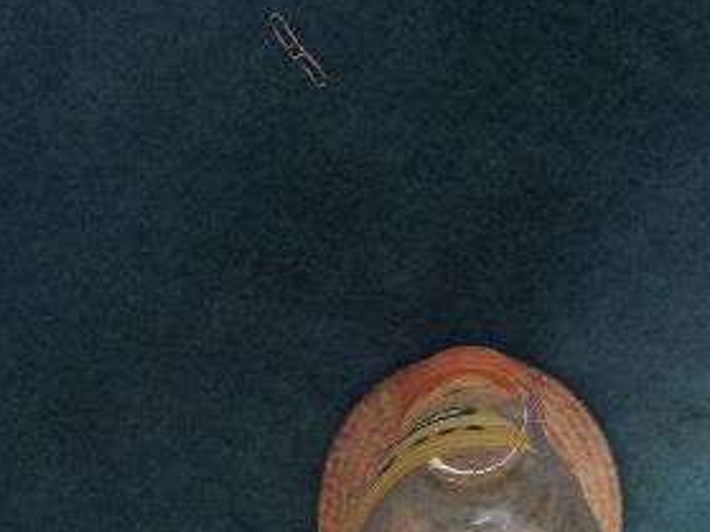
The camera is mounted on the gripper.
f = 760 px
| measured depth of the point at <657, 90> | 15.2 inches |
| measured depth of the point at <708, 288> | 15.2 inches |
| measured depth of the fruit drink bottle located at <469, 479> | 7.2 inches |
